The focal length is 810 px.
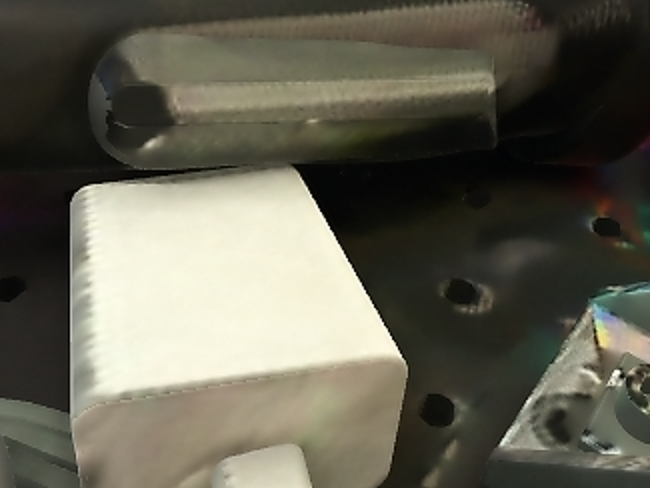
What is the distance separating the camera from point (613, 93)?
0.483 ft

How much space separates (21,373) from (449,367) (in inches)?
2.70

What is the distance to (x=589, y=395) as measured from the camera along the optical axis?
122 millimetres

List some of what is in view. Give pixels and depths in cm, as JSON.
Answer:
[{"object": "white charger", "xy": [157, 339], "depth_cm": 9.2}]

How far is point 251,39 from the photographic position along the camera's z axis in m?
0.121

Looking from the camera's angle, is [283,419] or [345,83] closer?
[283,419]

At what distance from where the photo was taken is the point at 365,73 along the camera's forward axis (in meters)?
0.125

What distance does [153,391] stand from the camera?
85 mm

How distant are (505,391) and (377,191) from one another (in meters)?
0.049

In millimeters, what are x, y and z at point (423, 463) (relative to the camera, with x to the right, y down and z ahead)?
(14, 32, 122)

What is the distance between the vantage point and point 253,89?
117 millimetres

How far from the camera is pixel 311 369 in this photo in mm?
90

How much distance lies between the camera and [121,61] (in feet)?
0.368

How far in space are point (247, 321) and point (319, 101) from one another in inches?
1.60

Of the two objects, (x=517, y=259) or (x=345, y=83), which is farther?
(x=517, y=259)

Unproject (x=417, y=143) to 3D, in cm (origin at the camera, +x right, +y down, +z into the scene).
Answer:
(1.5, -1.7, 13.4)

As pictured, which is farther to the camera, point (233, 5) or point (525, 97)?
point (525, 97)

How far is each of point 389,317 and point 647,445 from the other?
44 millimetres
